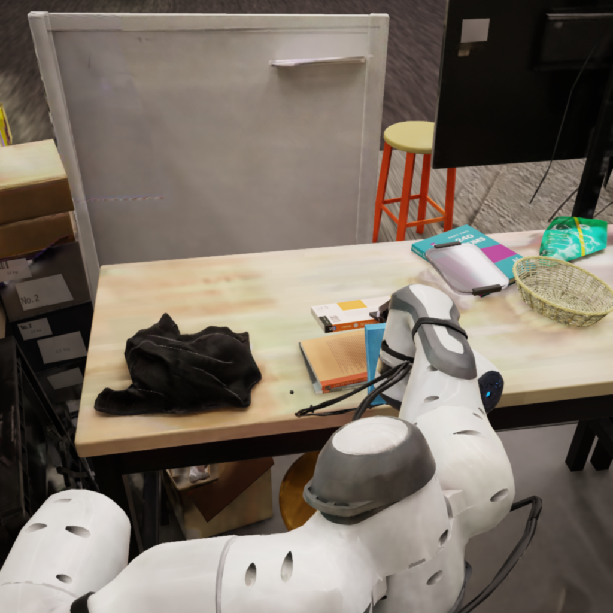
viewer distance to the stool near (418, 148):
3.1m
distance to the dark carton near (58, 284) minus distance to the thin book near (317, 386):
0.7m
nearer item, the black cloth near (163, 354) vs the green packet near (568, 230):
The black cloth
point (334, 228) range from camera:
2.5m
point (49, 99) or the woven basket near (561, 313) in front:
The woven basket near (561, 313)
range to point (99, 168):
2.4m
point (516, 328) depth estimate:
1.5m
